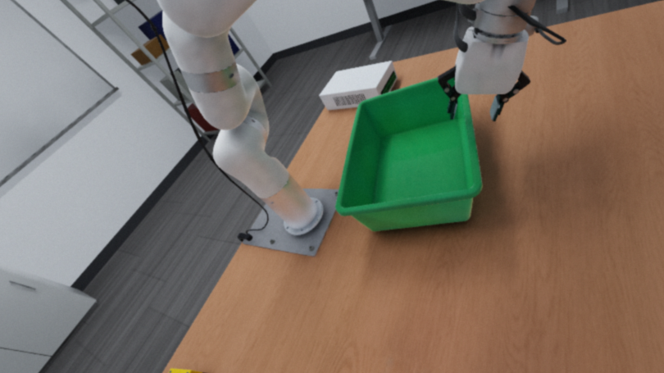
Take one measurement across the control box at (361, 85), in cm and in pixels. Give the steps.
Actual span ≈ 30.2 cm
Edges: (319, 94), (396, 79)
Span in pixels = √((396 - 319)² + (94 - 79)²) = 78 px
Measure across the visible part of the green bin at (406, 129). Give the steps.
Actual span ≈ 29.9 cm
Edges: (345, 161), (477, 146)
Span in pixels = √((477 - 345)² + (161 - 146)²) = 133 px
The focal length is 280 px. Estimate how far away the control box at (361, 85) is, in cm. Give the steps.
Depth = focal length · actual span / span in pixels = 280 · 30.2 / 78 = 108.4 cm
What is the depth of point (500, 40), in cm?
43.9
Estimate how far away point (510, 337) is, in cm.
45.9
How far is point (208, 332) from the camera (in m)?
0.717
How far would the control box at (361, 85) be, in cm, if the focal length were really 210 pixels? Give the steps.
Depth = focal length · actual span / span in pixels = 210 · 30.2 / 78 = 81.3 cm
